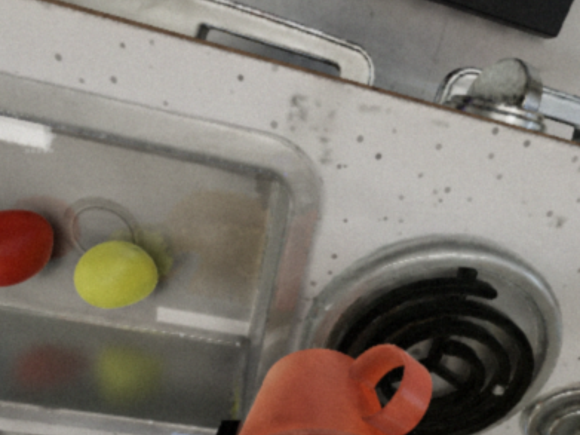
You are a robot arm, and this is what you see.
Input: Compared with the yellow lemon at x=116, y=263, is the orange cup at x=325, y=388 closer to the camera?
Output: Yes
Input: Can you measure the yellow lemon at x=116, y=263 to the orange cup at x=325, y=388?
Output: ~15.2 cm
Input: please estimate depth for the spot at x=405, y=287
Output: ~14.5 cm
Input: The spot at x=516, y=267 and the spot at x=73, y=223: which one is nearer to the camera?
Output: The spot at x=516, y=267
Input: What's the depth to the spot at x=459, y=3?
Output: ~57.9 cm
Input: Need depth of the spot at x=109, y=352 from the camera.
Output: ~23.8 cm
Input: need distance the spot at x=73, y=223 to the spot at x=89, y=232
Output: ~1.0 cm
